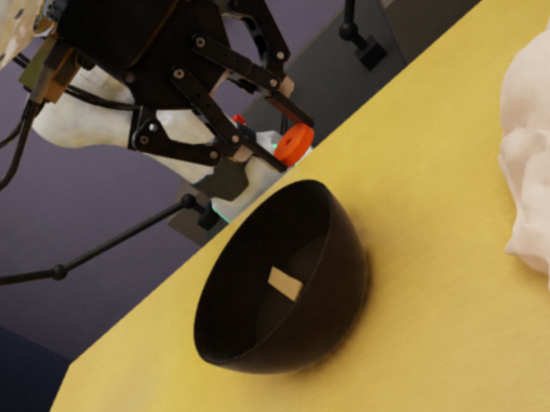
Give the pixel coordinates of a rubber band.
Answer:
(293, 291)

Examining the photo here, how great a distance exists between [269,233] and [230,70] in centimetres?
18.9

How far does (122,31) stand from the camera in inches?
10.85

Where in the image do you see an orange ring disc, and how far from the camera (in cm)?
(286,151), 34.8 cm

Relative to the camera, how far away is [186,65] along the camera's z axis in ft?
1.03

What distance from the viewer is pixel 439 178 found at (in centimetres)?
38.4

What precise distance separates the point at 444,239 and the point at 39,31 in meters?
0.30

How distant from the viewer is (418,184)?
1.314 feet

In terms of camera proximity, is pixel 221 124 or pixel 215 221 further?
pixel 215 221

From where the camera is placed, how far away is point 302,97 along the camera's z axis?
1.02 metres

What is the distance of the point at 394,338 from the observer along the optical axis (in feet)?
1.06

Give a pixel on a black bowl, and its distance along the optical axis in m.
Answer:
[323, 261], 0.320 m

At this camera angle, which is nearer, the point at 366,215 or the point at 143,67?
the point at 143,67

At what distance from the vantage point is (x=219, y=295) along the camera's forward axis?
1.479ft

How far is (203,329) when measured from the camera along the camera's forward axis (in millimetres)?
415

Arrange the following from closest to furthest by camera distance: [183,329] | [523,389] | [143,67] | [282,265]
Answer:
[523,389] < [143,67] < [282,265] < [183,329]

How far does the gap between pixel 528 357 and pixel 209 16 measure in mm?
272

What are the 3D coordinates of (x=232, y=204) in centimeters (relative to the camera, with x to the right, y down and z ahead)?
(-6.1, -0.3, 69.0)

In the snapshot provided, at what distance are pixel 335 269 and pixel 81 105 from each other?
1.396 ft

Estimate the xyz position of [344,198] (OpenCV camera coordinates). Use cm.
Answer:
(6.9, -0.7, 48.0)
